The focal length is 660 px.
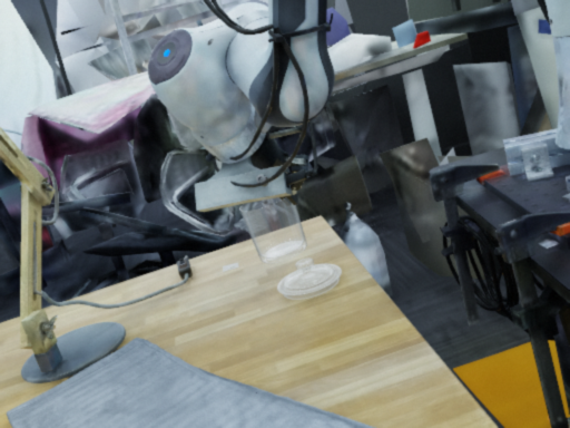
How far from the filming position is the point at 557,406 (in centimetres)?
77.1

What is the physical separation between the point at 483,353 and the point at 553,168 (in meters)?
1.164

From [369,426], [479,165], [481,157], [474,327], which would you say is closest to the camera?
[369,426]

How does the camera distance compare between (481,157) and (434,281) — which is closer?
(481,157)

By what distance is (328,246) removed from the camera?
105.5cm

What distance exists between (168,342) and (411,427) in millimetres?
411

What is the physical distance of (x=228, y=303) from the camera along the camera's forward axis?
0.955 meters

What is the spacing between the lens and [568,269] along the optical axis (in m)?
0.683

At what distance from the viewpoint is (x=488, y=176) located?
981mm

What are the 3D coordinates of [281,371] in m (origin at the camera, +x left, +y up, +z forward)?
(0.004, -0.174, 0.731)

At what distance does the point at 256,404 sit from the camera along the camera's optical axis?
66.9 cm

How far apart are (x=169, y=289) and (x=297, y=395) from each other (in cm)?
42.4

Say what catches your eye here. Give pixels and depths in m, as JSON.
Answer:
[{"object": "clear cup", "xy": [265, 223], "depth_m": 1.020}, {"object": "clear round lid", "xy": [312, 287], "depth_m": 0.891}, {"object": "desk lamp", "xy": [48, 358], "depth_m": 0.879}]

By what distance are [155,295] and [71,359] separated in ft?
0.648

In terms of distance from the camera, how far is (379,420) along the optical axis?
599 millimetres

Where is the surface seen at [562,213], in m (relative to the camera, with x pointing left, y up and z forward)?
(-0.307, 0.001, 0.731)

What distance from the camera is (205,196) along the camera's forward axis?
0.880m

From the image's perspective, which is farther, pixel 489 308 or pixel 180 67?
pixel 489 308
